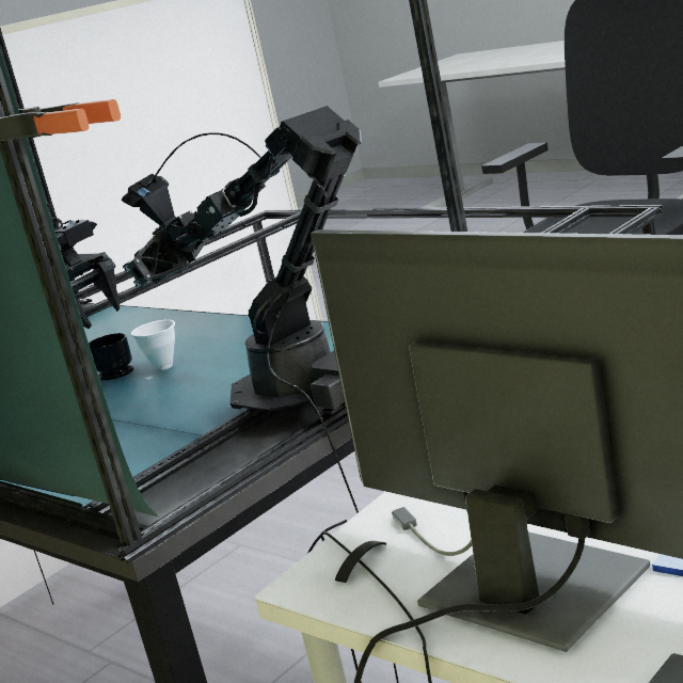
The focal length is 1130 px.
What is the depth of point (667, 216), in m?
3.247
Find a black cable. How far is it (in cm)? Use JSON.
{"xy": [376, 637], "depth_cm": 115.4}
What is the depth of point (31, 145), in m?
2.583
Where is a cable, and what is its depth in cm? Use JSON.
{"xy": [404, 518], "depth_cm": 136.4}
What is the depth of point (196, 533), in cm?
146.8
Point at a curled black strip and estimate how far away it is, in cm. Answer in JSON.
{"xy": [345, 569], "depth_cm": 128.5}
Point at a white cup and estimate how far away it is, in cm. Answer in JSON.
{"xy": [157, 333], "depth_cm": 201.3}
